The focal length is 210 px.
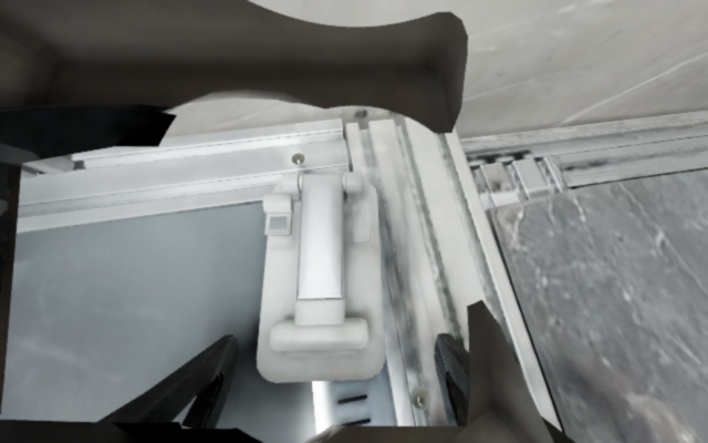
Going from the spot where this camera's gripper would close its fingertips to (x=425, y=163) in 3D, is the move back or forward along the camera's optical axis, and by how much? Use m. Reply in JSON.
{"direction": "forward", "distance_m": 0.064}

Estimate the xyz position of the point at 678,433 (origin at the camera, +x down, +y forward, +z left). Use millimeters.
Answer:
(118, 118, -180)

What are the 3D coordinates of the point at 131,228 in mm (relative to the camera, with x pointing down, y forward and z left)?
(5, 136, 142)

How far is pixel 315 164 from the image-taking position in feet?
0.50

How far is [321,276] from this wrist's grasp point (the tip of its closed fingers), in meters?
0.03

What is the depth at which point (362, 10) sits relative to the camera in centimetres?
11.0

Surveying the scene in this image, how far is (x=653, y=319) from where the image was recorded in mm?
136

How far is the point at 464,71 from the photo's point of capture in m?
0.01

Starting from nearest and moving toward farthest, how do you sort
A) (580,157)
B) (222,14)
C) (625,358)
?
(222,14)
(625,358)
(580,157)

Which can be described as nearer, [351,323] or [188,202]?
[351,323]

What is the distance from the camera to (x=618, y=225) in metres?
0.15

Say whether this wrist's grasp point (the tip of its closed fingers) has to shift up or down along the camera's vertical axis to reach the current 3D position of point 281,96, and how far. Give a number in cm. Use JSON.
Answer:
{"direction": "up", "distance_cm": 6.8}

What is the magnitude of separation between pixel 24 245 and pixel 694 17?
0.46 meters

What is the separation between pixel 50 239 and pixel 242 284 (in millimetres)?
124

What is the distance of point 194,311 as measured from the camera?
0.12 metres

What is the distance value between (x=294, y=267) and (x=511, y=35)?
19.7 centimetres

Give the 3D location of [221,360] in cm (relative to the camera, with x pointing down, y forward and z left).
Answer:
(5.7, 8.7, 5.4)

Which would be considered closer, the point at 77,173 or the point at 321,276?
the point at 321,276

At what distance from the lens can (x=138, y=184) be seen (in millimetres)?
143

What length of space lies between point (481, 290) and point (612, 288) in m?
0.09

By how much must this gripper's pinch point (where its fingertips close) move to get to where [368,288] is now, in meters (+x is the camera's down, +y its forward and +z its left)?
(-0.022, 0.018, -0.016)

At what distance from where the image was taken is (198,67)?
16mm

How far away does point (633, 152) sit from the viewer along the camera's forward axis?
19.0 centimetres

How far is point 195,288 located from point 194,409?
6.4 cm

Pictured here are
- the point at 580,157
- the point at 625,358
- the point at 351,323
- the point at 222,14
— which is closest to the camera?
the point at 222,14

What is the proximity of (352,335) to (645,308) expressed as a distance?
193 millimetres

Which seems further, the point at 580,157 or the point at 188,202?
the point at 580,157
